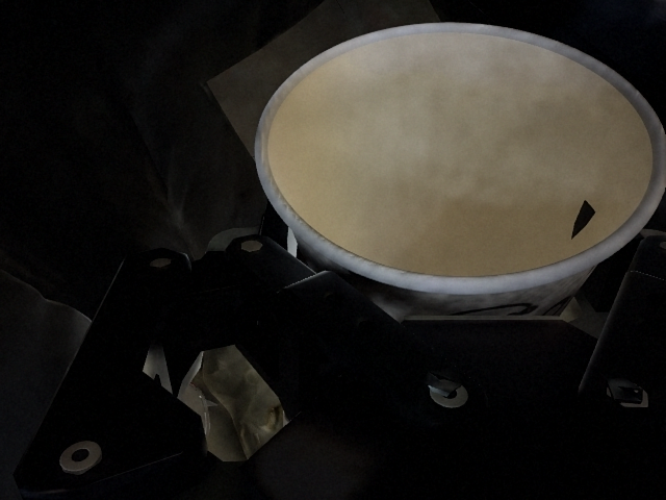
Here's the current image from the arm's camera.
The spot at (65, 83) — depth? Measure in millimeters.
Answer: Relative to the camera, the spot at (65, 83) sits at a depth of 379 mm.
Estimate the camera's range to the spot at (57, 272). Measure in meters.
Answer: The estimated depth of the spot at (57, 272) from the camera is 0.483 m.
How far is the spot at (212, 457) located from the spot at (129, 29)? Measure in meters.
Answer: The vector from the spot at (212, 457) to the spot at (129, 29) has a length of 0.368 m.
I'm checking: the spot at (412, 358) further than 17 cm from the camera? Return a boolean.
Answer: False
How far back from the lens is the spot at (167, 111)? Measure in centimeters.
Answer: The spot at (167, 111) sits 40.7 cm from the camera.
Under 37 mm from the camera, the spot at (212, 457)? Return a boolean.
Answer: False
